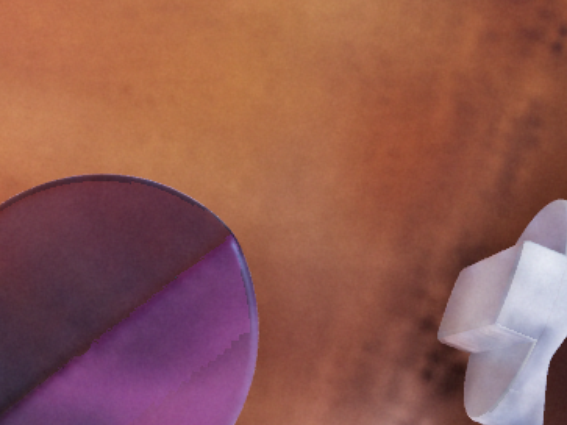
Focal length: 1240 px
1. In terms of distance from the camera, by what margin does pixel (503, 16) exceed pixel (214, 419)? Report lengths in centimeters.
7.9 centimetres
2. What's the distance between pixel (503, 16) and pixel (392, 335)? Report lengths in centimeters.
4.7 centimetres
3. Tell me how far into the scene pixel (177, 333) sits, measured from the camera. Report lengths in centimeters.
9.2 centimetres
